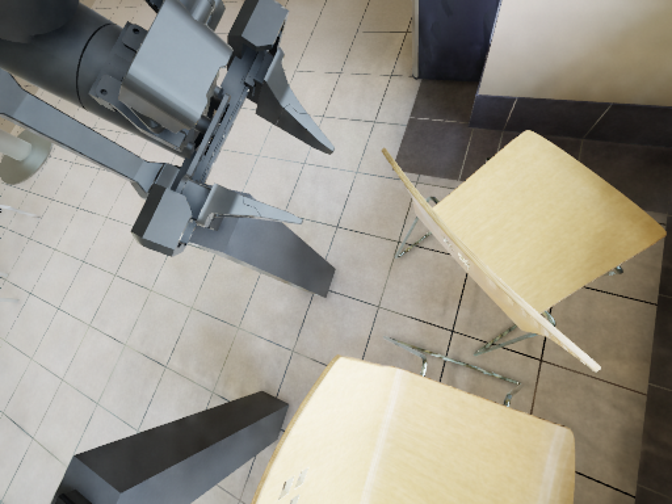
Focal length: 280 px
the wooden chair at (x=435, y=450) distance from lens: 0.6 m
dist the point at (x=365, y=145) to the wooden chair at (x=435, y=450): 1.3 m
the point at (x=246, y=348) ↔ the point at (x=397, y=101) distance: 1.4 m
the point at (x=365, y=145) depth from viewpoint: 1.4 m
